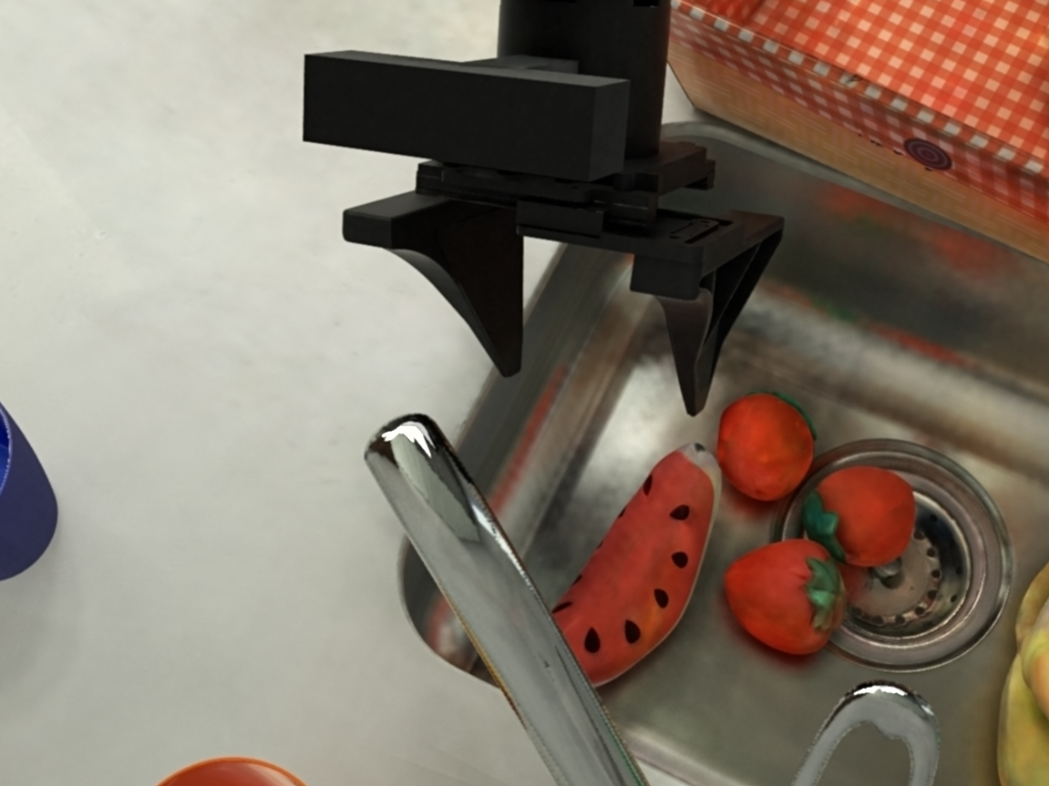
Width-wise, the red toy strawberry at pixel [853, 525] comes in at 5.5 cm.
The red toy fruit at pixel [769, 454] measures 4.9 cm across.
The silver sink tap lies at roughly 41.2 cm from the camera.
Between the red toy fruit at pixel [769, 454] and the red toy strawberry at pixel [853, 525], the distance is 5.2 cm.
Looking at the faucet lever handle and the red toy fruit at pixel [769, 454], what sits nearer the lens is the faucet lever handle.
